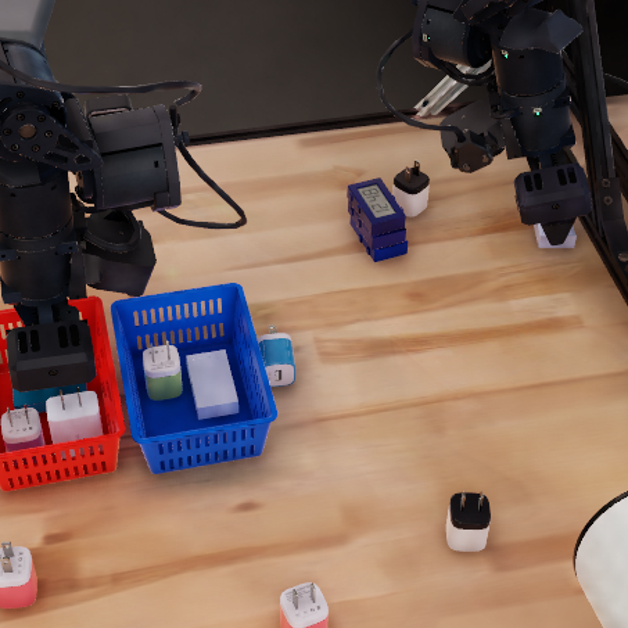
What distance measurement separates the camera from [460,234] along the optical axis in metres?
1.152

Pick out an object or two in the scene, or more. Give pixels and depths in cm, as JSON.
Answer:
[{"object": "blue digital timer", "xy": [376, 239], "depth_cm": 110.3}, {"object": "black white adapter", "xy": [466, 505], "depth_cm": 89.2}, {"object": "blue basket", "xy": [237, 437], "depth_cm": 93.0}, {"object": "white box", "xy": [203, 374], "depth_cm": 100.0}]

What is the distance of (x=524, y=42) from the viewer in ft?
3.238

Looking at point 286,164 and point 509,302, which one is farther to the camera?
point 286,164

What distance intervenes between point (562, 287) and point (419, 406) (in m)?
0.197

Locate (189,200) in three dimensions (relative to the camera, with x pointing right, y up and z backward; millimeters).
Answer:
(-120, 109, -1181)

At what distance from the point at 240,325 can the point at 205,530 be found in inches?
7.12

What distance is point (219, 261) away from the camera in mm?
1121

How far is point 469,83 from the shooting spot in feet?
3.541

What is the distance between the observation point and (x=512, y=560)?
901 mm

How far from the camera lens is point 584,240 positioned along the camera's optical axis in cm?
114.9

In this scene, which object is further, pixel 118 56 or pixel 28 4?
pixel 118 56

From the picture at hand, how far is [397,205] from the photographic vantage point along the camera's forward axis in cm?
111.0

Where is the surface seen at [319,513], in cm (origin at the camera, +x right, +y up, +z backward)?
(0.4, -15.0, -92.7)

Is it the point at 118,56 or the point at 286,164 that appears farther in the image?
the point at 118,56

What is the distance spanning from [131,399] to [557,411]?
13.57 inches

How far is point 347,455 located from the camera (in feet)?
3.171

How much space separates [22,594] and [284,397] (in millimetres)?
267
